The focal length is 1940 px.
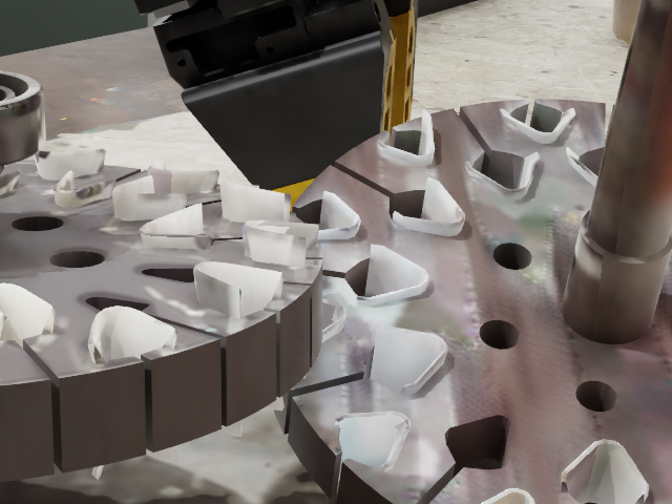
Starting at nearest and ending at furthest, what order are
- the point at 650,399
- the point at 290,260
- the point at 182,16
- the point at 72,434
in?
the point at 72,434 → the point at 290,260 → the point at 650,399 → the point at 182,16

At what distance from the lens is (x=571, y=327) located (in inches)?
17.34

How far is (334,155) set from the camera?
0.55 metres

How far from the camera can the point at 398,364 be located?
0.43 metres

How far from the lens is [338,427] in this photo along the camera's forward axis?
41.2 centimetres

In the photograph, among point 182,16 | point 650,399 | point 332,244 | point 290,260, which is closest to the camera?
point 290,260

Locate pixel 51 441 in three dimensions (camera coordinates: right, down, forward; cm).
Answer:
(-4.9, 3.3, 33.5)

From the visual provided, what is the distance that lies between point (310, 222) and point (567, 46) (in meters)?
0.47

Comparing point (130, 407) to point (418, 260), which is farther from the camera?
point (418, 260)

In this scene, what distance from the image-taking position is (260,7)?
1.787 ft

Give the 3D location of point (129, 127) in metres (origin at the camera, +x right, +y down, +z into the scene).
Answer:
(-0.079, -0.048, 0.744)

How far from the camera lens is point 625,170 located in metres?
0.41

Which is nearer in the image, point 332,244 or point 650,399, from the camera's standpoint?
point 650,399

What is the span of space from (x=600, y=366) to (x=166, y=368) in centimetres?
12.6

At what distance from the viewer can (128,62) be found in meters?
0.84

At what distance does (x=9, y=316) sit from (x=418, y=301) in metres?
0.11

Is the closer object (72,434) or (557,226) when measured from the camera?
(72,434)

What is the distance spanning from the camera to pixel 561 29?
95.7 centimetres

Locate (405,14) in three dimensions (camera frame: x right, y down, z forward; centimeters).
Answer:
(2.1, -7.3, 59.6)

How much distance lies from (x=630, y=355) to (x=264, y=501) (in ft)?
0.29

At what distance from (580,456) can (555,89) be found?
0.45 m

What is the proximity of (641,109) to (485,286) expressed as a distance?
7.0 centimetres

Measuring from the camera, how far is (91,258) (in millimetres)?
403
